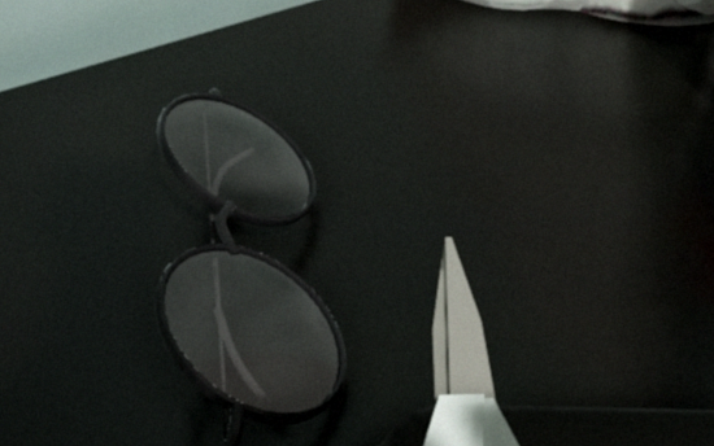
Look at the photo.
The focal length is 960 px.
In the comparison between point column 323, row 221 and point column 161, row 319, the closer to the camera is point column 161, row 319.
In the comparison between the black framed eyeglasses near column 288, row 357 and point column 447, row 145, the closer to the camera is the black framed eyeglasses near column 288, row 357.
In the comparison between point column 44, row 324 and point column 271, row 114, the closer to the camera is point column 44, row 324.
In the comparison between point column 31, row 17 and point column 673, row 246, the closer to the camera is point column 673, row 246.
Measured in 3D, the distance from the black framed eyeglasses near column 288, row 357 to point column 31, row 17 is 7.3 inches.
